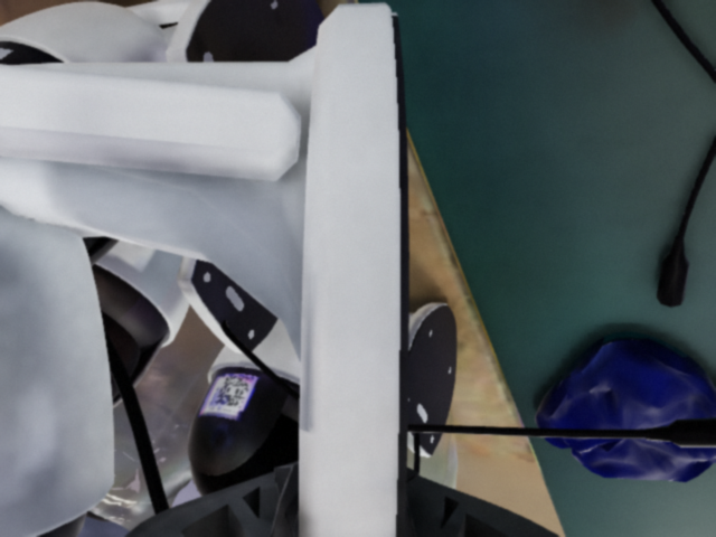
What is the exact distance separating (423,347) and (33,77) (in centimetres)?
35.4

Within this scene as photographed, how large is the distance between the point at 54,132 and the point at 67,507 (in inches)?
2.44

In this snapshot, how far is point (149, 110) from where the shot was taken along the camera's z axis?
0.096m

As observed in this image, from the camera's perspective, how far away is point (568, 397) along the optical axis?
0.505 m

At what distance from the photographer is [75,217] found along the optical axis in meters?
0.112

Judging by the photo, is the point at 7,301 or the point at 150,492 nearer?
the point at 7,301

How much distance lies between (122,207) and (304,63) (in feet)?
0.124

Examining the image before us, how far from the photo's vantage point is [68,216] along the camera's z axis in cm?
11.2

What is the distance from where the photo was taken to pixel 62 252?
0.122 meters

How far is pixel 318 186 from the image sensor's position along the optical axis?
0.089 metres

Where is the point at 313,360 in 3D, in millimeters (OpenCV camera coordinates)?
(-6, 12, 84)

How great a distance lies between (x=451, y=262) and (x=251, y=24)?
21.6 cm

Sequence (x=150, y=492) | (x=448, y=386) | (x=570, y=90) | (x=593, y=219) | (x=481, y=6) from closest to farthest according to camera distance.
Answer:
(x=150, y=492), (x=481, y=6), (x=570, y=90), (x=593, y=219), (x=448, y=386)

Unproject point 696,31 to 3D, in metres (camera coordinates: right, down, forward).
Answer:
(0.150, -0.105, 0.296)

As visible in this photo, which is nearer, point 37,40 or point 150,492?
point 150,492

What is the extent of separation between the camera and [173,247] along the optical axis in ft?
0.378

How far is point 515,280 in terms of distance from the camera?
448 millimetres

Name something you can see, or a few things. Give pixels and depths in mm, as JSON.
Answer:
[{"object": "black cable", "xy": [672, 264], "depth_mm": 386}]
